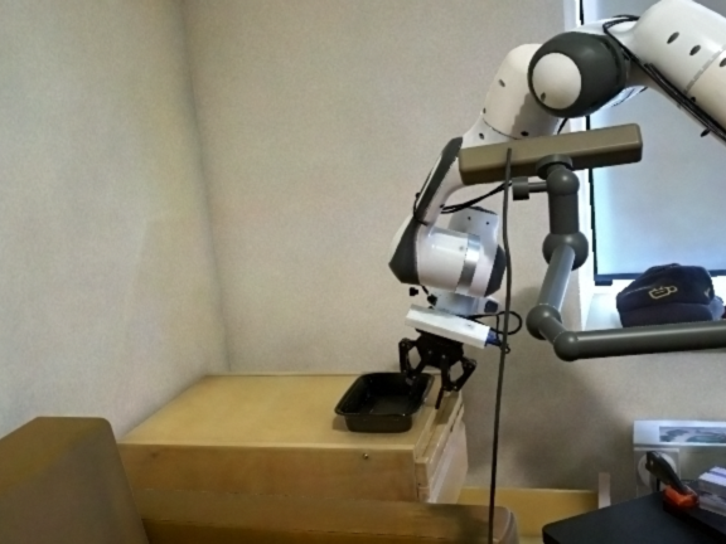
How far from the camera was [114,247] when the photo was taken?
1.635 meters

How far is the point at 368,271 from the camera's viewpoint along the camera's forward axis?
192.7 cm

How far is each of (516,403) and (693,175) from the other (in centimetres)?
66.3

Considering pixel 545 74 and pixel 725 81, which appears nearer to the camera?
pixel 725 81

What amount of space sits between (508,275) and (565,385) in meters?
1.086

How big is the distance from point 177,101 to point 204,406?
63.8 centimetres

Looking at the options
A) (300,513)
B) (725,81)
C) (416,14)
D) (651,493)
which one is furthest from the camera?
(416,14)

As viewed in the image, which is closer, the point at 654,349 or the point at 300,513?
the point at 654,349

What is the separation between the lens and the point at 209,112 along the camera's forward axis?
1953 mm

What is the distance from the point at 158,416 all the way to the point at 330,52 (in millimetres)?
808

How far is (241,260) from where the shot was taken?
200.8 cm

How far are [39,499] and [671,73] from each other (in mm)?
953

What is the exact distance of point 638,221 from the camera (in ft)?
6.928

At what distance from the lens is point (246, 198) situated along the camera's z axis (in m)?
1.972

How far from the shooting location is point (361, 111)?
73.06 inches

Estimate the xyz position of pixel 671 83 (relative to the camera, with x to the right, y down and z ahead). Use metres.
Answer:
(0.356, -0.218, 1.066)

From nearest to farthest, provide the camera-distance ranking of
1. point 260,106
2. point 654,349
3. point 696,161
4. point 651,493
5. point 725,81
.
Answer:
1. point 654,349
2. point 725,81
3. point 651,493
4. point 260,106
5. point 696,161

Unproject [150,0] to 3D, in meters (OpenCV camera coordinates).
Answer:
(-0.426, -0.544, 1.794)

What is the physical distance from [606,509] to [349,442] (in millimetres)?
472

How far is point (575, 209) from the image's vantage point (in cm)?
86.2

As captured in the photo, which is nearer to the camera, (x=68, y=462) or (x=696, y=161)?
(x=68, y=462)

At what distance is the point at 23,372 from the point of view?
1.381 m

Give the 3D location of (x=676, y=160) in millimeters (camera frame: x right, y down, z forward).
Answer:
(698, -249, 2060)
